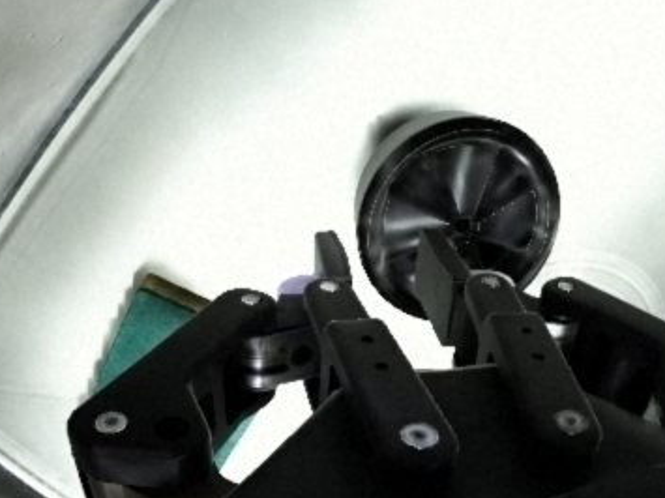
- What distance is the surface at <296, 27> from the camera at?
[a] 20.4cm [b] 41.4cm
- a
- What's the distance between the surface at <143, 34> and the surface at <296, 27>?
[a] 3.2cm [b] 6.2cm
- b
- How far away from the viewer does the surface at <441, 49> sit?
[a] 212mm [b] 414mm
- a
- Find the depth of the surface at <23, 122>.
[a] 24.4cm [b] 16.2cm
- b
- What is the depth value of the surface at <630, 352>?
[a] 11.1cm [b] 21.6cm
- a
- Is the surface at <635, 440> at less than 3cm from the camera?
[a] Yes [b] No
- b
